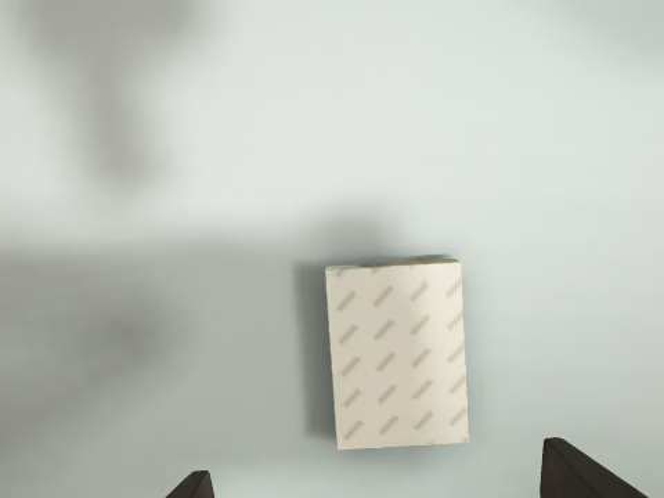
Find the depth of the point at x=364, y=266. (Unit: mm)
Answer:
Close to 166 mm.
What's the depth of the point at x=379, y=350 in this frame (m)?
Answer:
I'd estimate 0.165 m.
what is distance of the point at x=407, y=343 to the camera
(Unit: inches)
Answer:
Approximately 6.5 in.
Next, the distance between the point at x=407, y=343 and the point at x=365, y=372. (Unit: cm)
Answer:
Around 1.4 cm.
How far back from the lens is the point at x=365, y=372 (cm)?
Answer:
Approximately 16.5 cm.
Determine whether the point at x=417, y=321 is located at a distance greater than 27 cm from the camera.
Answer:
No.
